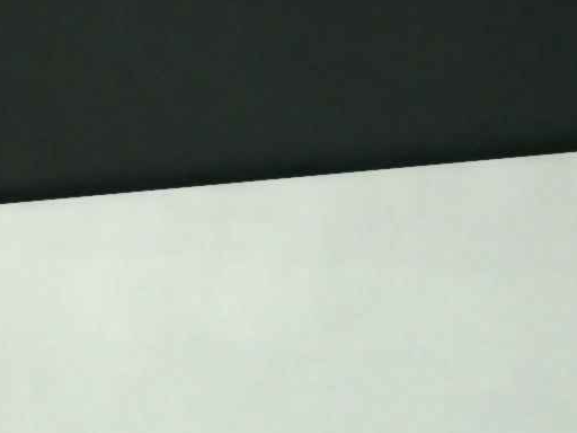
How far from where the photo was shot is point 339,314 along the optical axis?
286mm

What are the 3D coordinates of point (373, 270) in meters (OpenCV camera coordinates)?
(0.017, 0.010, 0.289)

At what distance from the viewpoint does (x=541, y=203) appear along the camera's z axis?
0.964ft

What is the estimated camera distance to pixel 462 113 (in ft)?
0.998

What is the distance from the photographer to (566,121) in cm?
30.5

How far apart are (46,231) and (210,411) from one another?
0.048 meters

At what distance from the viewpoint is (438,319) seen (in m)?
0.287

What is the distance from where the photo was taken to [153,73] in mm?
302

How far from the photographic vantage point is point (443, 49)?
1.007 ft

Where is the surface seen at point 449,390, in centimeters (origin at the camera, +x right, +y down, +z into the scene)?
(3.1, 3.3, 28.4)

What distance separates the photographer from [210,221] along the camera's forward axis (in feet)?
0.948

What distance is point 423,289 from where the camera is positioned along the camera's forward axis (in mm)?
288

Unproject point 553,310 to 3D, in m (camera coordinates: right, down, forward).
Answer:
(0.052, 0.018, 0.289)
